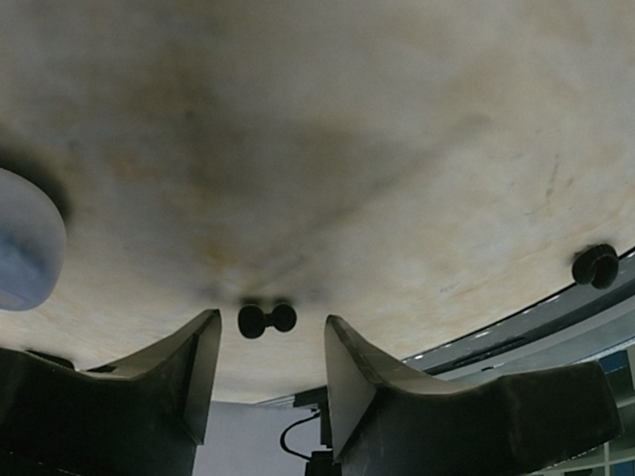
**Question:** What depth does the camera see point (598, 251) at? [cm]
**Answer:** 11.6

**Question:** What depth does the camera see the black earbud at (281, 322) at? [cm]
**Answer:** 14.1

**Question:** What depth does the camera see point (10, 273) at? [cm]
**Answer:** 5.9

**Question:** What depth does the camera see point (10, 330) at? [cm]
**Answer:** 20.0

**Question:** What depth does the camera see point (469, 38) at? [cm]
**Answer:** 5.2

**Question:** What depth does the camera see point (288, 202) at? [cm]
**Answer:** 9.1

